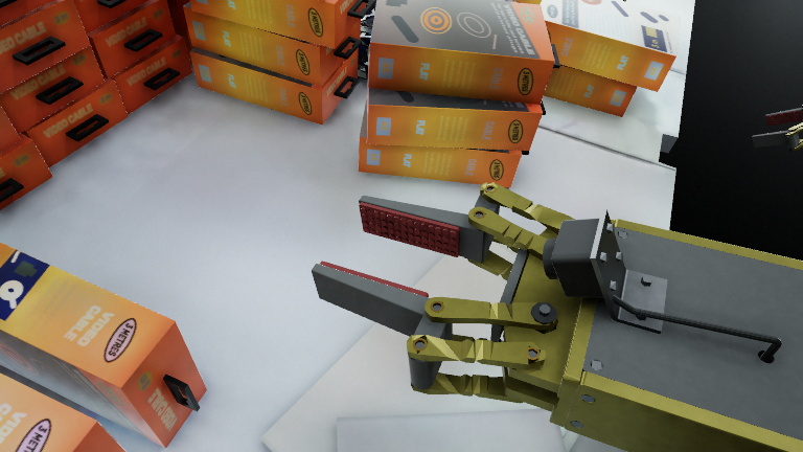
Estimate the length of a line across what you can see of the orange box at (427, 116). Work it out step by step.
Actual size ≈ 15.8 cm
Edges: (367, 113), (538, 123)
Size in pixels = √((538 - 367)² + (123 - 113)²) = 171 px
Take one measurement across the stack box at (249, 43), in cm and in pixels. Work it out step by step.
Actual size ≈ 17.9 cm
Edges: (190, 37), (352, 54)
Size in pixels = √((352 - 190)² + (54 - 37)²) = 163 px
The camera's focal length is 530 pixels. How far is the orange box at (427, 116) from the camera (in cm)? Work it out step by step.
Depth = focal length × actual size / size in pixels = 530 × 15.8 / 171 = 49.0 cm
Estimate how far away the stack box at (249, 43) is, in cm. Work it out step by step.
Depth = focal length × actual size / size in pixels = 530 × 17.9 / 163 = 58.2 cm
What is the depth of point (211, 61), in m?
0.580
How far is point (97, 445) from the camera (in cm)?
28.2
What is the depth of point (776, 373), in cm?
19.4
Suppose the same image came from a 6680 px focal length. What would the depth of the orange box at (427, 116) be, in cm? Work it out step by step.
Depth = focal length × actual size / size in pixels = 6680 × 15.8 / 171 = 617.2 cm
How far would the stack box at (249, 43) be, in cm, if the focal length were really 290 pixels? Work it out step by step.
Depth = focal length × actual size / size in pixels = 290 × 17.9 / 163 = 31.8 cm
